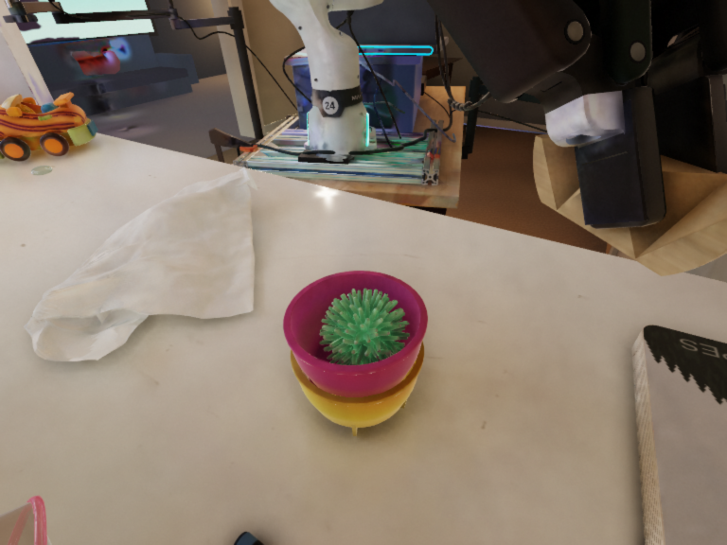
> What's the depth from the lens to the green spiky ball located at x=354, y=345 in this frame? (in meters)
0.149 metres.
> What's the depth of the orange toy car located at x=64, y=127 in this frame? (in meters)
0.488 metres.
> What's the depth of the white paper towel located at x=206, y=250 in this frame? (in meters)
0.274 metres.
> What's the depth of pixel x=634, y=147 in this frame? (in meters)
0.100 metres.
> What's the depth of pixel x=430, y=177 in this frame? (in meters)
0.858 metres.
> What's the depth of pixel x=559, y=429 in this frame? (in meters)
0.168 metres.
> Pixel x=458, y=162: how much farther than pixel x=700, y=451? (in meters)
0.832 metres.
